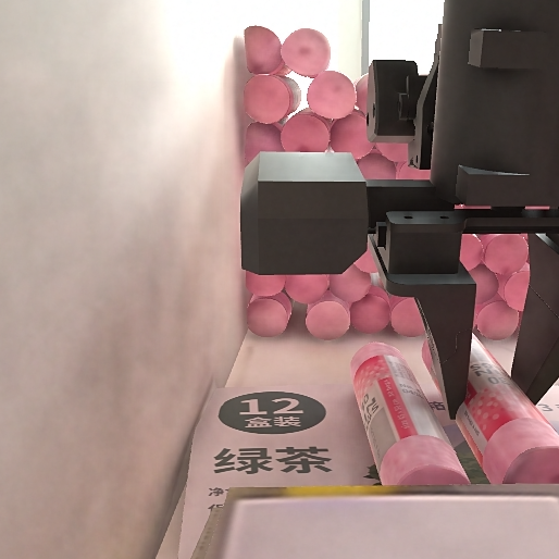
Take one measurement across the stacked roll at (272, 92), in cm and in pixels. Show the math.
Physical size: about 2.7 cm
Opposite edges: (272, 73), (272, 122)
Size in pixels = 122 - 73 = 49 px
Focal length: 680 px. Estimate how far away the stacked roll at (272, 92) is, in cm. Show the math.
Distance from the camera = focal length * physical size / size in pixels = 680 * 2.7 / 49 = 37.5 cm
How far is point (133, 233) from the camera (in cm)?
20.1
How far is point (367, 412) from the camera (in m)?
0.27
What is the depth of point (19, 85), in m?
0.13
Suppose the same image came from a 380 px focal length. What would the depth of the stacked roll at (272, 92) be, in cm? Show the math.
Distance from the camera = focal length * physical size / size in pixels = 380 * 2.7 / 49 = 20.9 cm
